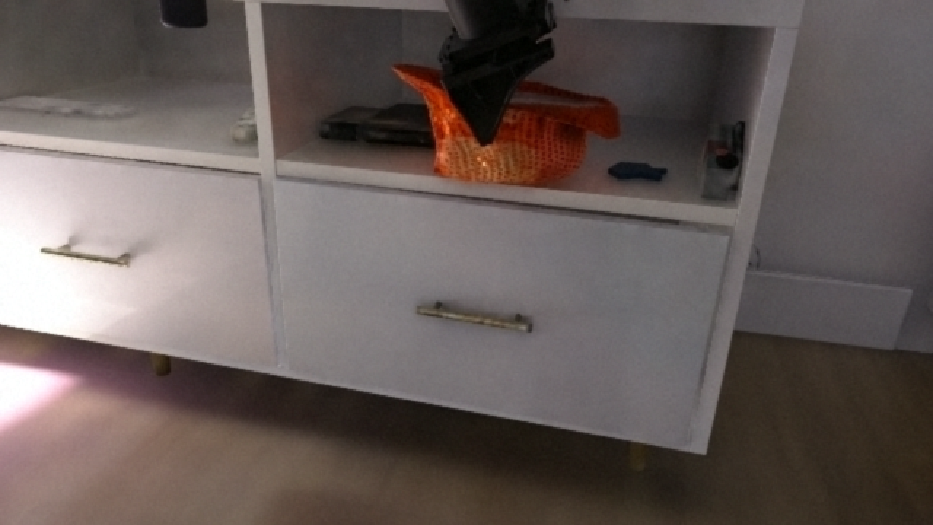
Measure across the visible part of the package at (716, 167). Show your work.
Real size ≈ 8.3 cm
Edge pixels: (707, 198), (729, 125)
Apparent size = √((729 − 707)² + (198 − 125)²) = 76 px
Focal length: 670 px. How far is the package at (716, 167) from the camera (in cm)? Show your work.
Depth = focal length × real size / apparent size = 670 × 8.3 / 76 = 73.2 cm
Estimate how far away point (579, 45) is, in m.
1.076
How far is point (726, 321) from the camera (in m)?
0.723
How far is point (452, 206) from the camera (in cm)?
74.5
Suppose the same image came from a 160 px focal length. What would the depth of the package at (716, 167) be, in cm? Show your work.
Depth = focal length × real size / apparent size = 160 × 8.3 / 76 = 17.5 cm
